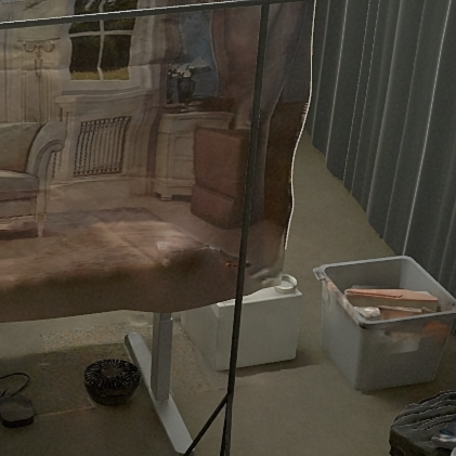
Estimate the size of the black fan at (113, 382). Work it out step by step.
Actual size ~ 20.3 cm
Opposite edges: (83, 382), (140, 382)
Apparent size = 140 - 83 = 57 px
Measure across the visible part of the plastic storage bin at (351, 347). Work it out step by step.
Actual size ~ 47.5 cm
Opposite edges: (380, 257), (395, 386)
Apparent size = sqrt((395 - 380)**2 + (386 - 257)**2) = 130 px
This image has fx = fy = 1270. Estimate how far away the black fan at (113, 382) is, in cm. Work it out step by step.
Distance = focal length * actual size / apparent size = 1270 * 20.3 / 57 = 452.3 cm
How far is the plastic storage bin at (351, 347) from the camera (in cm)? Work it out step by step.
Distance = focal length * actual size / apparent size = 1270 * 47.5 / 130 = 464.0 cm
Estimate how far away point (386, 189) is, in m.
5.273
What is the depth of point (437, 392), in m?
4.605
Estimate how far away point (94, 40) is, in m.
3.342
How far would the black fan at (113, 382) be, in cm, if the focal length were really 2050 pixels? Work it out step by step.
Distance = focal length * actual size / apparent size = 2050 * 20.3 / 57 = 730.1 cm
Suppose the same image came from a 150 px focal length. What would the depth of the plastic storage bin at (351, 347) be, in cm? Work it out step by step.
Distance = focal length * actual size / apparent size = 150 * 47.5 / 130 = 54.8 cm
